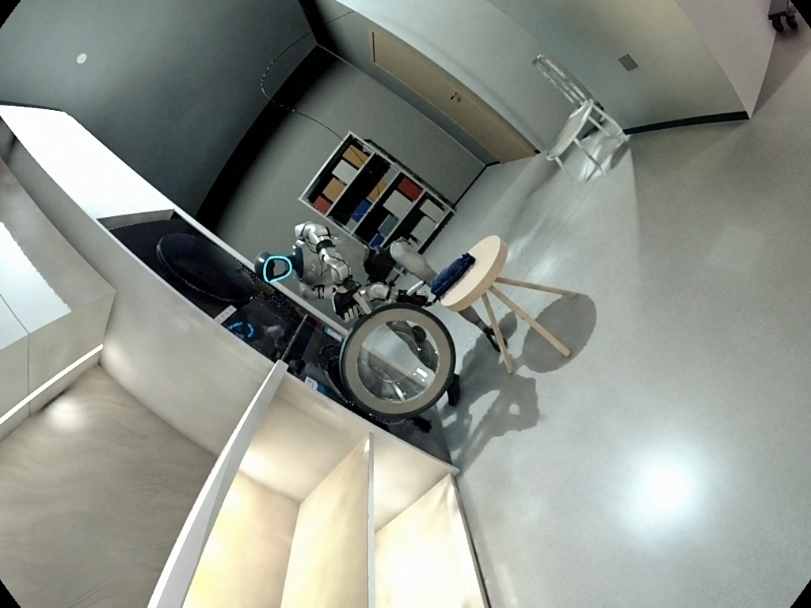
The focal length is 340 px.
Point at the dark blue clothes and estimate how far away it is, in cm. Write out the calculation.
Position in the image: (454, 271)
Edge pixels: (432, 293), (470, 255)
Span in pixels = √((470 - 432)² + (293 - 255)²) = 54 px
Actual span ≈ 21.4 cm
Distance = focal length × actual span / span in pixels = 340 × 21.4 / 54 = 134.7 cm
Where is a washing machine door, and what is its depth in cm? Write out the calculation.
Position in the image: (390, 384)
Edge pixels: (370, 414), (423, 308)
Span in pixels = √((423 - 370)² + (414 - 308)²) = 119 px
Actual span ≈ 45.4 cm
Distance = focal length × actual span / span in pixels = 340 × 45.4 / 119 = 129.7 cm
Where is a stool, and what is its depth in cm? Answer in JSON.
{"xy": [489, 248], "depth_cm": 122.6}
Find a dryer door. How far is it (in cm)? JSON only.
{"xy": [203, 270], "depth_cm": 115.8}
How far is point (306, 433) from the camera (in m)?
1.150
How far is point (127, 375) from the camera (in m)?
1.024
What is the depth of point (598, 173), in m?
1.729
